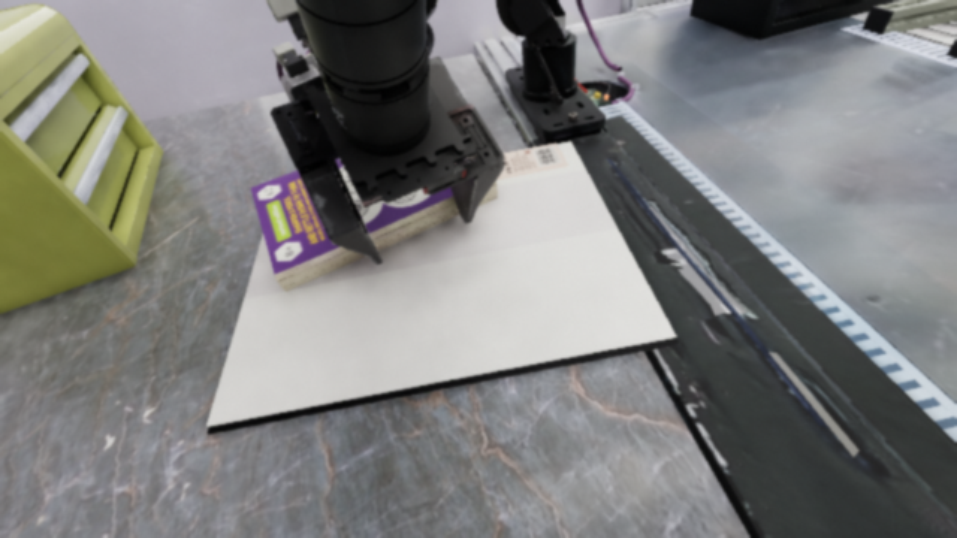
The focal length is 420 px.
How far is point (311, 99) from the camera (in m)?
0.261
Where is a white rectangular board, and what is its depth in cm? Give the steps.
Position in the image: (414, 314)
Edges: (239, 316), (624, 242)
Size in the image = √((624 − 239)² + (316 − 242)²) = 392 px
Real size ≈ 30.4 cm
Depth = focal length × real size / size in the image = 420 × 30.4 / 392 = 32.6 cm
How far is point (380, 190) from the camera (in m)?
0.251
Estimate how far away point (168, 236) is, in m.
0.433
